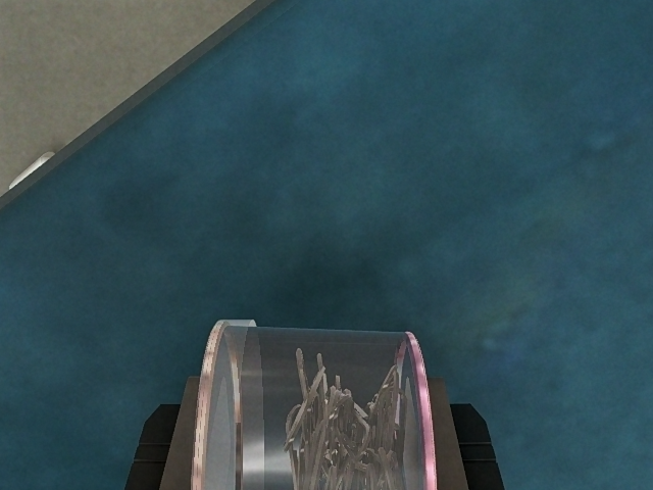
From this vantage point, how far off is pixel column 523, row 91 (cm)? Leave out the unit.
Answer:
14.6
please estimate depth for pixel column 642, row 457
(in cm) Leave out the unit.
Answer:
19.1
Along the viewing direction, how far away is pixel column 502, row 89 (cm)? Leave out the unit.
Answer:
14.6
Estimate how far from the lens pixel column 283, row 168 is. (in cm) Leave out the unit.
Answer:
15.3
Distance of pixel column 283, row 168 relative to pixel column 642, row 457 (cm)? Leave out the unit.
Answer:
11.5
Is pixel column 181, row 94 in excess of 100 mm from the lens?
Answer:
yes
